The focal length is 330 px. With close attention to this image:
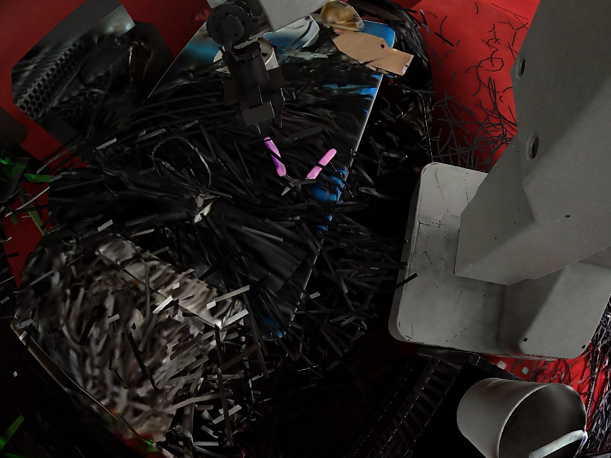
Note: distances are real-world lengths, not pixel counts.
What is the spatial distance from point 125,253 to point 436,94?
1300mm

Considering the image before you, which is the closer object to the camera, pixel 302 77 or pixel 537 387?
pixel 537 387

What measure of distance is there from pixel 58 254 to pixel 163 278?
23.8 cm

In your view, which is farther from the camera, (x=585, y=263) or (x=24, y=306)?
(x=585, y=263)

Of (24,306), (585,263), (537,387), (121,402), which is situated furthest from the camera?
(585,263)

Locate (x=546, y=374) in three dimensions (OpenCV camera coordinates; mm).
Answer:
(825, 503, 856)

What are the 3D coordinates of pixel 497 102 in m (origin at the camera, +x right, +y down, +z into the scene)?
(0.843, -0.551, 1.215)

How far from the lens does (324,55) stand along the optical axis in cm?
76.2

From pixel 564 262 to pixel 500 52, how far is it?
139.6 cm

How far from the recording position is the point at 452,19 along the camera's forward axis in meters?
1.42

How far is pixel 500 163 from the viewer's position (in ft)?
1.71

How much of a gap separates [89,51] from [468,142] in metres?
1.38

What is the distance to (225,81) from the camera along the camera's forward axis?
72.8 centimetres

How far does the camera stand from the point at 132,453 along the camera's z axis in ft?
3.10

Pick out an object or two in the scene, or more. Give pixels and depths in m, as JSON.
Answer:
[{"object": "scattered black strips", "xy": [421, 71], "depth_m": 0.890}, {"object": "grey cylindrical container", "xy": [490, 416], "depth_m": 0.335}, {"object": "beige cardboard sheet", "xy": [348, 43], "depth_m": 0.761}]

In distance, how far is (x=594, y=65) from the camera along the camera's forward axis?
0.509 feet

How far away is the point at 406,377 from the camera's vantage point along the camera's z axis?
3.035ft

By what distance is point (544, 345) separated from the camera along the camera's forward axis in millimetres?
585
